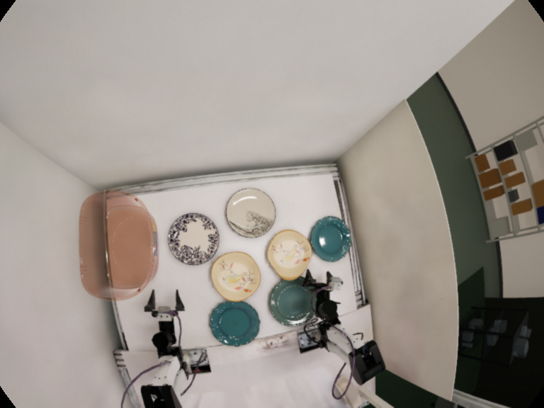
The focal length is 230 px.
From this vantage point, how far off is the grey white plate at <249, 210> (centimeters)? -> About 97.5cm.
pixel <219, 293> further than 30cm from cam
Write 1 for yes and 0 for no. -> 1
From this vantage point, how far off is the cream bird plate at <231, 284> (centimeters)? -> Maybe 88.1cm.
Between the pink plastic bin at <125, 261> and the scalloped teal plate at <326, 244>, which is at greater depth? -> The scalloped teal plate, it's more distant.
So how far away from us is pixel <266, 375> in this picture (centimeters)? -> Its depth is about 81.4cm.
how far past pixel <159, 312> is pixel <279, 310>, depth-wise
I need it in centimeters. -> By about 29.6cm.
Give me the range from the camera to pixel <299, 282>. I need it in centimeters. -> Its depth is about 93.6cm.
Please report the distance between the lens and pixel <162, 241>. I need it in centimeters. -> Around 87.0cm.
